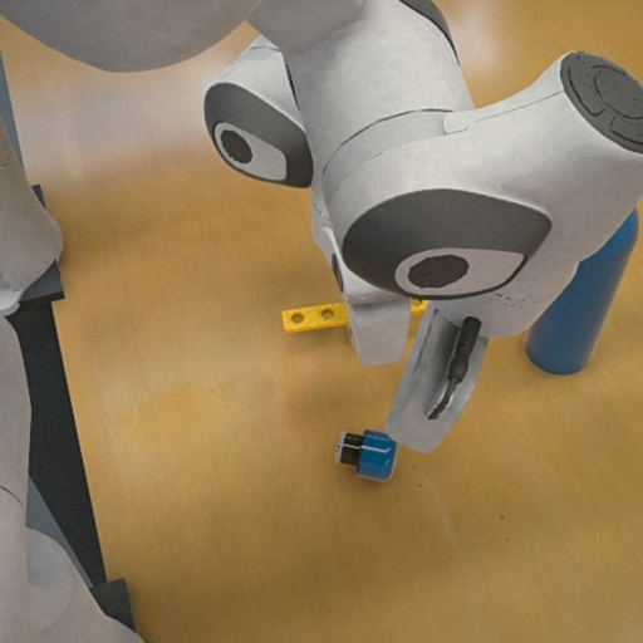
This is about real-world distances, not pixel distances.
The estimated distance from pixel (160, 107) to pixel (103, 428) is 47.3cm.
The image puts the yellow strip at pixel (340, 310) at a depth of 88.1cm.
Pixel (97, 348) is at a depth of 91.2cm.
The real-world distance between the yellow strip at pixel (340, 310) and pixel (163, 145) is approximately 36.7cm.
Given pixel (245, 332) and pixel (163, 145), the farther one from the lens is pixel (163, 145).
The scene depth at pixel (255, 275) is 96.9cm.
